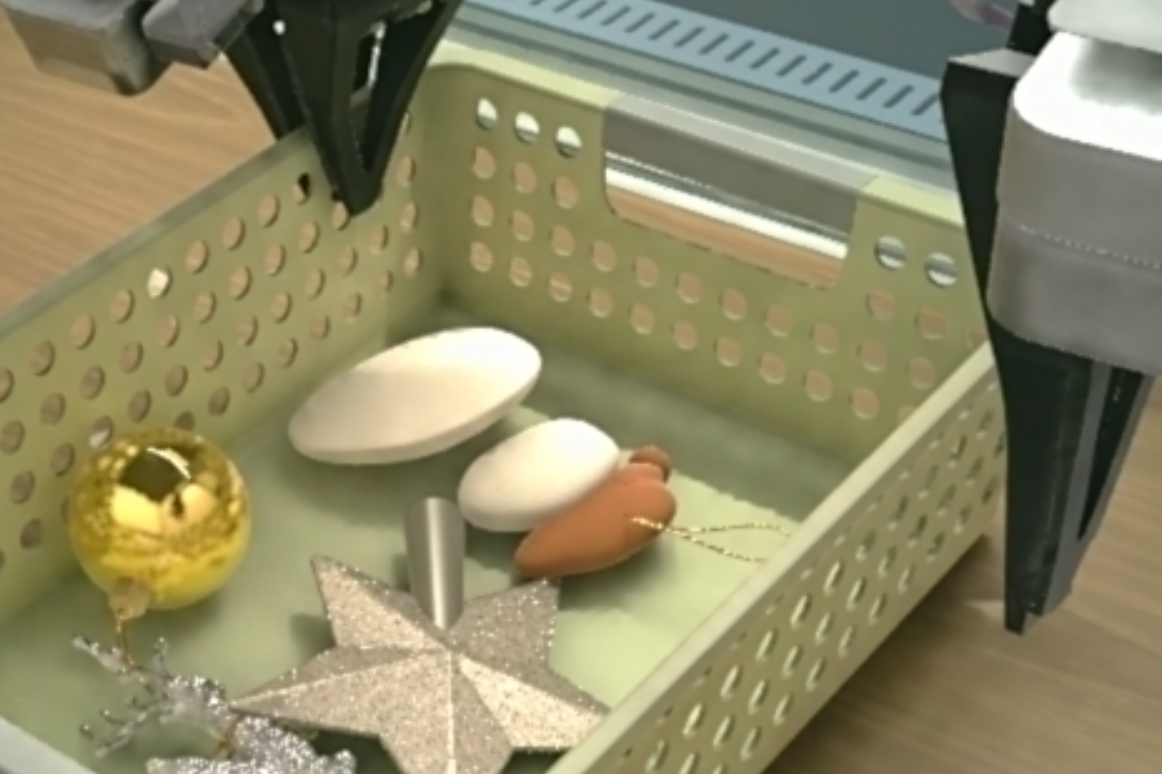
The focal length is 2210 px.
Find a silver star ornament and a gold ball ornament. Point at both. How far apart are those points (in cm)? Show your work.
Silver star ornament: pixel (459, 670), depth ~ 54.1 cm
Gold ball ornament: pixel (136, 524), depth ~ 56.0 cm
Gap across the image ~ 8.9 cm
Depth gap = 56.0 - 54.1 = 1.9 cm
Straight-line distance = sqrt(gap across the image**2 + depth gap**2) = sqrt(8.9**2 + 1.9**2) = 9.1 cm
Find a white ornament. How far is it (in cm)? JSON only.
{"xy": [569, 509], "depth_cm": 59.1}
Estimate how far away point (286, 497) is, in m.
0.62
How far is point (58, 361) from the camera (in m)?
0.57
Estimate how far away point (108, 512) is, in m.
0.56
